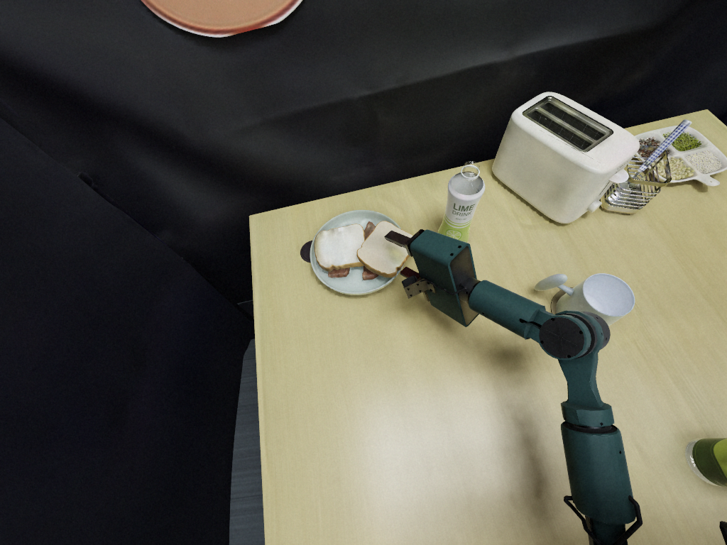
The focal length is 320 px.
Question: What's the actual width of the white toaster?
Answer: 22.8 centimetres

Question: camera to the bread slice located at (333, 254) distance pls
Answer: 68.2 centimetres

